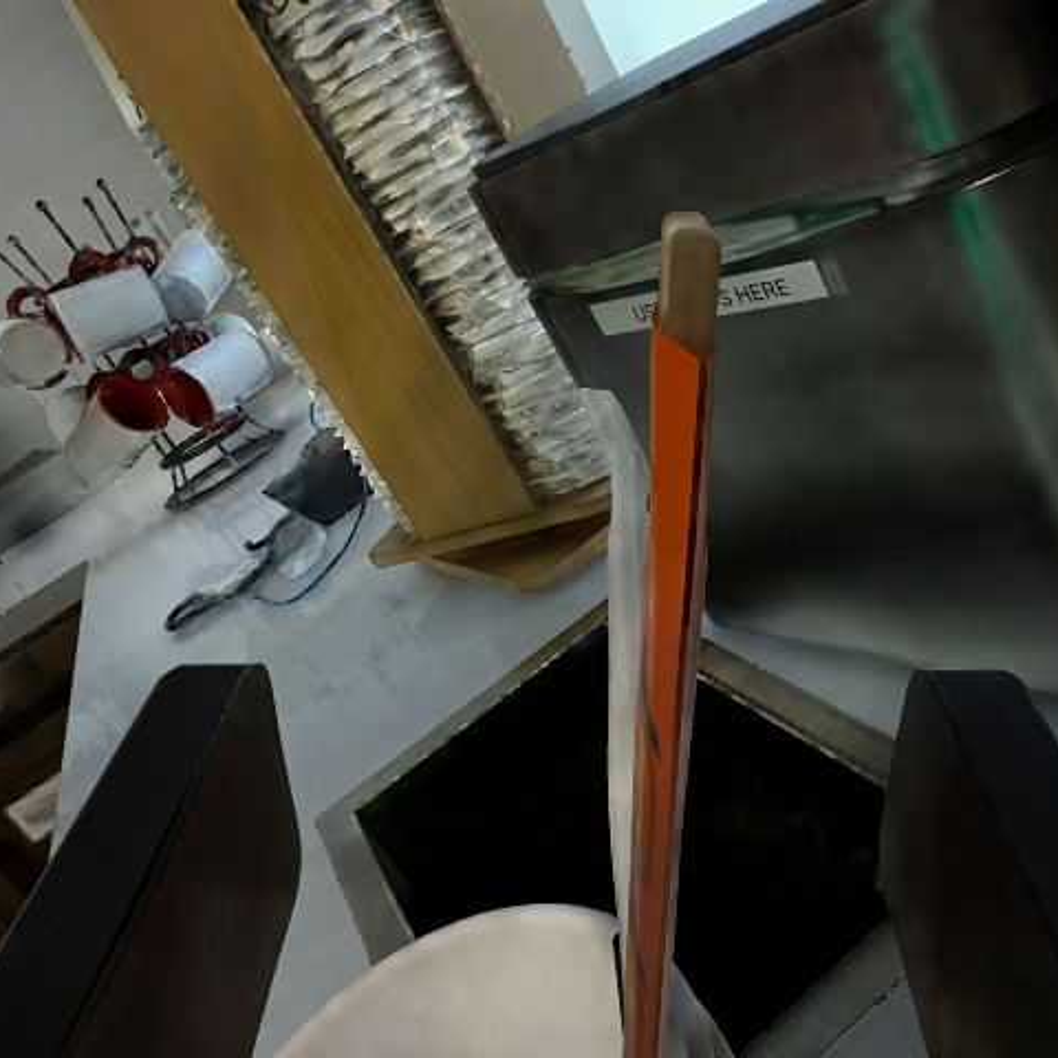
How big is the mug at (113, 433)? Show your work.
Physical size ≈ 14.0 cm
Endpoints: (84, 477), (147, 383)
Size in the image = sqrt((147 - 84)^2 + (477 - 383)^2) = 113 px
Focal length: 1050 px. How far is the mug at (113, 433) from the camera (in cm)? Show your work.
Depth = focal length * physical size / size in the image = 1050 * 14.0 / 113 = 130.1 cm
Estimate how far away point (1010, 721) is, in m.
0.066
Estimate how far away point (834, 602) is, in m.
0.385
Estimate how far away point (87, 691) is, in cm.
88.9
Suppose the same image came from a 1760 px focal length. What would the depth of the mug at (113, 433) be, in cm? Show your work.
Depth = focal length * physical size / size in the image = 1760 * 14.0 / 113 = 218.1 cm
